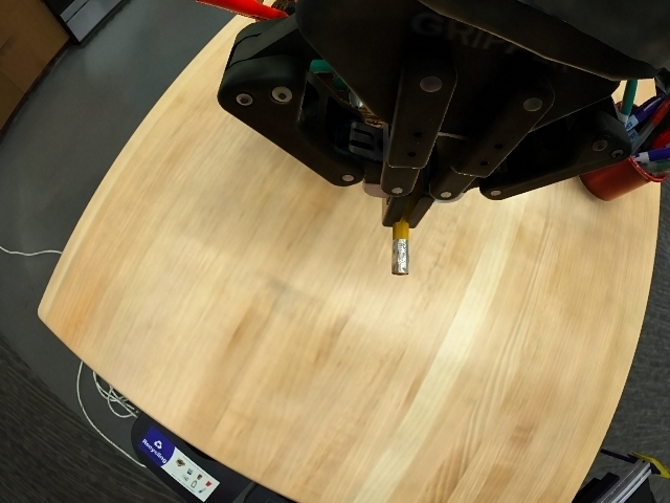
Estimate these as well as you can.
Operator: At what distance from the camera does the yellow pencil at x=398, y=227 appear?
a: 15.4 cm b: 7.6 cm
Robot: a
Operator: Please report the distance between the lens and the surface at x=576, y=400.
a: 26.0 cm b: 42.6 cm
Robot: a
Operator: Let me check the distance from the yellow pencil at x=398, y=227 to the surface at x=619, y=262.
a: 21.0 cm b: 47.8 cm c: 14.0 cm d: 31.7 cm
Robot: d
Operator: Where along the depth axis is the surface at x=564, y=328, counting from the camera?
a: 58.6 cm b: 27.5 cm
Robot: b
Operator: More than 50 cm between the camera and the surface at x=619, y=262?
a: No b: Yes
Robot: a
